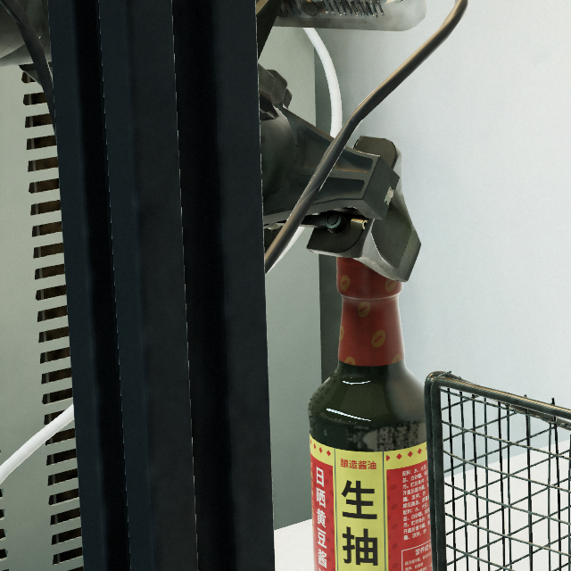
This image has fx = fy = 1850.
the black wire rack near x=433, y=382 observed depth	69 centimeters
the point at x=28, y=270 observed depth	119 centimeters
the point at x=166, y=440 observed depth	37 centimeters
